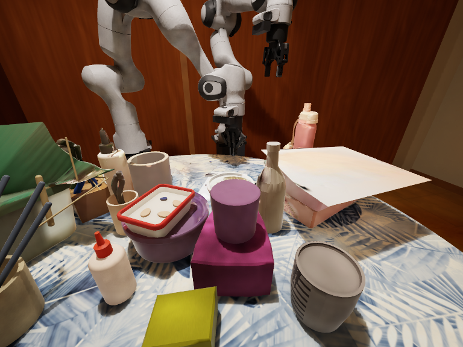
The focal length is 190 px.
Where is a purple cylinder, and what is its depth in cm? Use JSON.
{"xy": [237, 218], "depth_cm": 28.9}
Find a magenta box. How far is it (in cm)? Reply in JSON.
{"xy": [207, 262], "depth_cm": 28.8}
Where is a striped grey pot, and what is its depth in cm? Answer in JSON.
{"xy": [317, 277], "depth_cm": 25.0}
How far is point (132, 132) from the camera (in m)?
0.91
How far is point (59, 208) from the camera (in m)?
0.40
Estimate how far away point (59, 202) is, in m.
0.40
